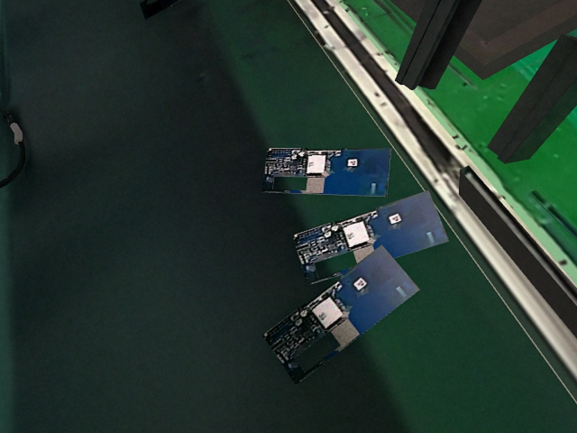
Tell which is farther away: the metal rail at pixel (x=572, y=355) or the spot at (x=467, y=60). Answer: spot at (x=467, y=60)
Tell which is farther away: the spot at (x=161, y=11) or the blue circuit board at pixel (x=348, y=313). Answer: spot at (x=161, y=11)
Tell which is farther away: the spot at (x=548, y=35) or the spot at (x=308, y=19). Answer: spot at (x=308, y=19)
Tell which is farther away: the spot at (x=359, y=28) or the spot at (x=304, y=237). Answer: spot at (x=359, y=28)
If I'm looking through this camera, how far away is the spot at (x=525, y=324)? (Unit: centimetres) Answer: 26.6
